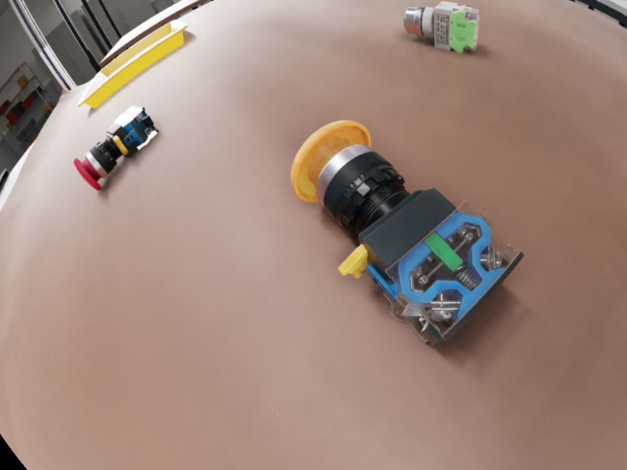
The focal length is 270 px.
Prompt: From this vantage point, how far off is pixel (574,352) (mm)?
Response: 63 mm.

Prompt: Is pixel (529,103) more remote from the camera than the push button at (99,160)? (yes/no)
Response: No.

Prompt: Need depth of the yellow tray at (117,67) from the camera. Measure in mm.
Response: 521 mm.

Prompt: In three-dimensional space, how far apart are the yellow tray at (117,67) and the push button at (99,160) (mm)?
Response: 636 mm.

Prompt: What's the distance from my viewpoint to pixel (517,176) (mm)?
Response: 104 mm.

Prompt: Guess how far pixel (53,114) is from the lens. Measure in mm.
Response: 531 mm.

